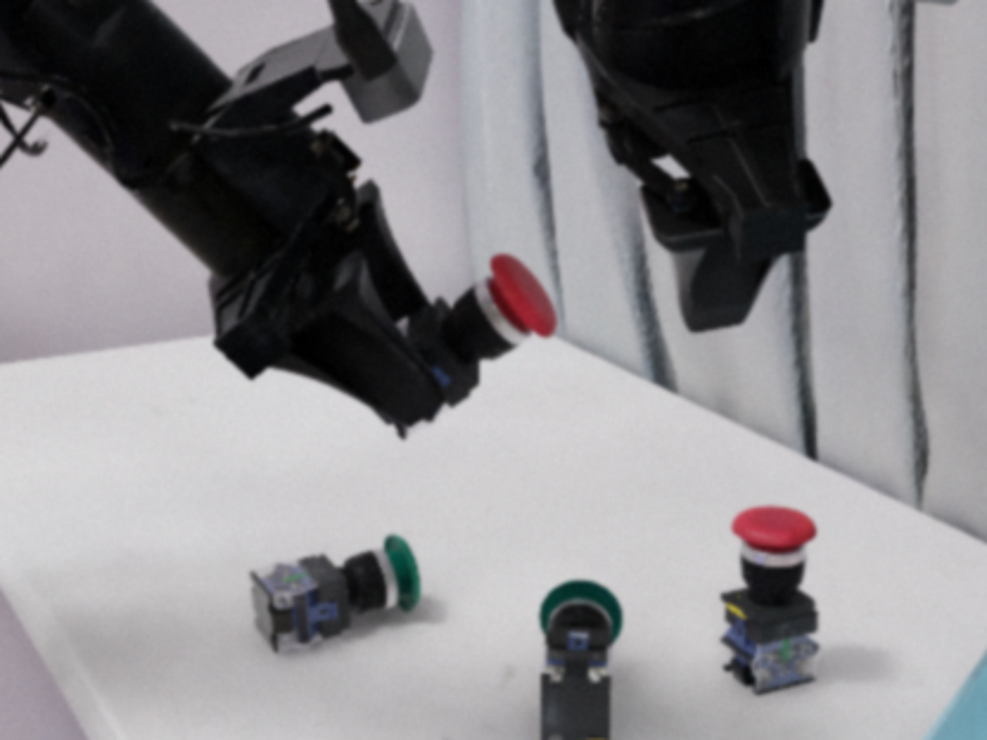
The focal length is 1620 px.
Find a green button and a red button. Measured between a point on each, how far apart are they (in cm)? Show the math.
Green button: pixel (587, 658), depth: about 68.7 cm
Red button: pixel (494, 326), depth: about 61.8 cm
Offset across the image: about 15.2 cm
Depth offset = 68.7 - 61.8 = 6.9 cm
Total distance = sqrt(offset across the image^2 + depth offset^2) = sqrt(15.2^2 + 6.9^2) = 16.7 cm
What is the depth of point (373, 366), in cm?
61.1
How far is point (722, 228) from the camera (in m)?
0.474
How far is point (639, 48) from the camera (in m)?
0.477
